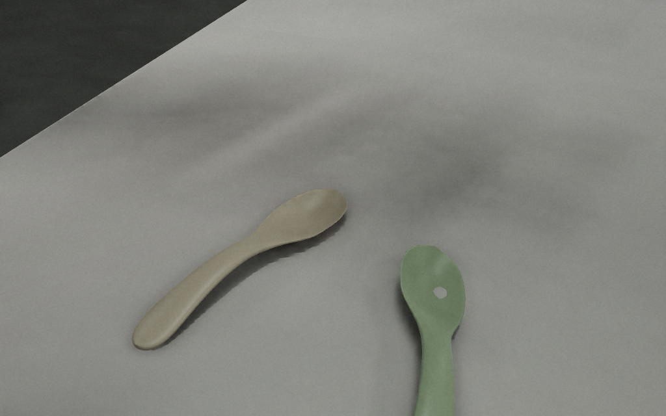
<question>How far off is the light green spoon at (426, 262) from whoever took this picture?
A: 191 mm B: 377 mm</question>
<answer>B</answer>
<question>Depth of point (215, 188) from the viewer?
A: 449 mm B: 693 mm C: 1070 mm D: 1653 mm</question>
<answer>A</answer>
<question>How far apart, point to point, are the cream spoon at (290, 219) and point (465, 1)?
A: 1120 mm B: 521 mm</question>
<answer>B</answer>
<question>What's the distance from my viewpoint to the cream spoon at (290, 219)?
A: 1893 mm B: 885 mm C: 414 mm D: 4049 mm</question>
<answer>C</answer>
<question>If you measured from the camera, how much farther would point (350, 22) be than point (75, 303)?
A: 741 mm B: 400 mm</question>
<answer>B</answer>
